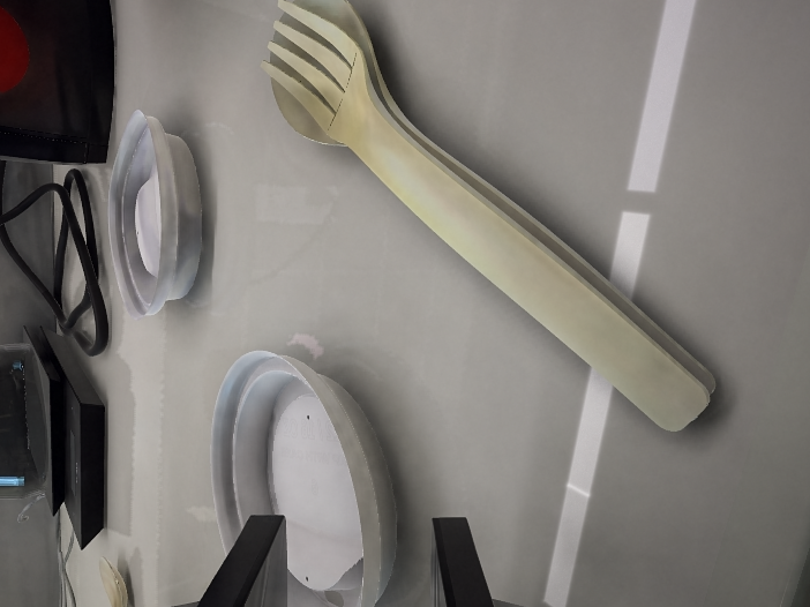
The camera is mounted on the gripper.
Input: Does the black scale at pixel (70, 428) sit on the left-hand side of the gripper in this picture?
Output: yes
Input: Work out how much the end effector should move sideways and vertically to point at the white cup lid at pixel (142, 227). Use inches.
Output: 4.6 in to the left and 3.2 in up in the gripper frame.
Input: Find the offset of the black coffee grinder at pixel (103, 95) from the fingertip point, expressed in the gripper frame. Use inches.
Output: Should be 6.4 in to the left, 6.4 in up and 9.5 in forward.
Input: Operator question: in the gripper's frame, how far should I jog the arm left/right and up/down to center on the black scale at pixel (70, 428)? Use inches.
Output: To center the black scale at pixel (70, 428) on the tool axis, the gripper moves 8.9 in to the left and 2.3 in down.
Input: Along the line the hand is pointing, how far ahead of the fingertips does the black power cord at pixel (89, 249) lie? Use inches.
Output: Approximately 11.3 in.
